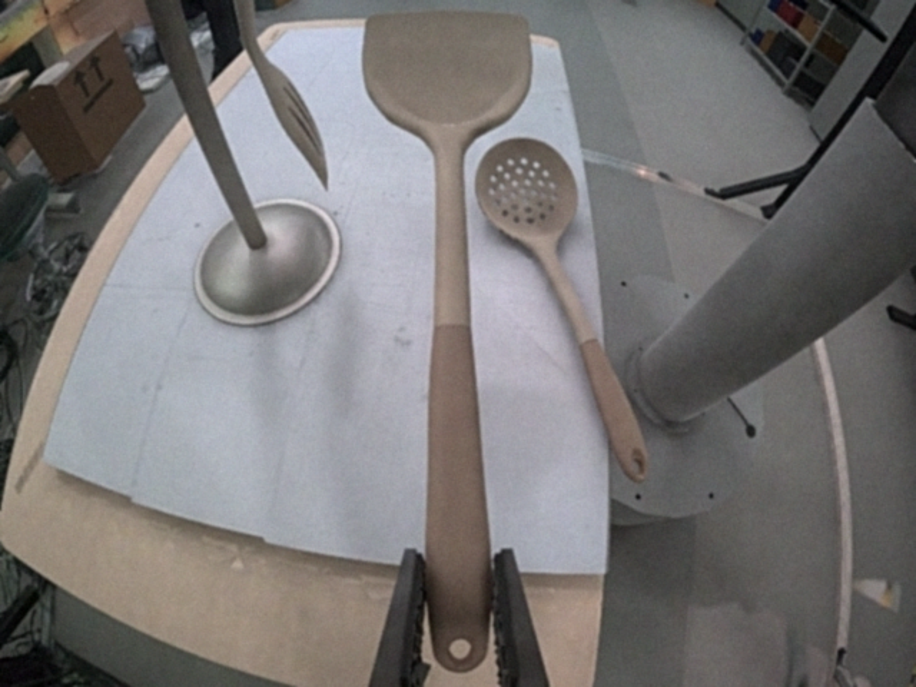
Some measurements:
how far in front of the tool tip is the slotted spatula at pixel x=299, y=120, along the approach
Tell me briefly. 146 mm ahead.
Is the skimmer spoon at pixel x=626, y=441 within a radius of 160 mm around the gripper fingertips? No
Teleop check: in the wrist view, should I jog up or down to line up with the slotted spatula at pixel x=299, y=120, and how far? Tell me briefly. The slotted spatula at pixel x=299, y=120 is 202 mm up.
What's the lateral misalignment of the slotted spatula at pixel x=299, y=120 relative to the jaws? Tell me briefly. 104 mm to the left.
Say how far the tool tip is from the steel utensil stand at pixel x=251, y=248. Tell me briefly. Something like 319 mm.
